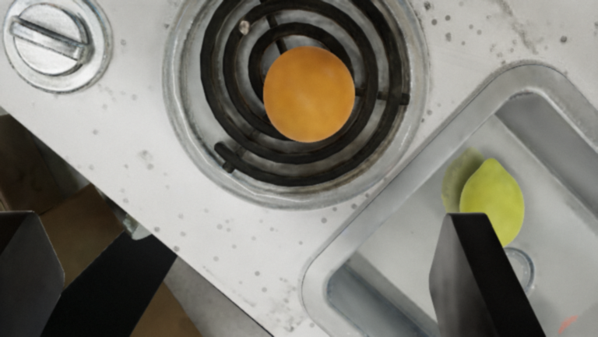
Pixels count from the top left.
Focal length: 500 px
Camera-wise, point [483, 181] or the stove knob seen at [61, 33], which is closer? stove knob seen at [61, 33]
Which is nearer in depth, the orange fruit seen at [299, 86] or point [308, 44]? orange fruit seen at [299, 86]
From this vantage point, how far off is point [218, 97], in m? 0.244
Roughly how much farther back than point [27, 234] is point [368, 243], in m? 0.253
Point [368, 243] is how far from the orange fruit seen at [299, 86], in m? 0.170
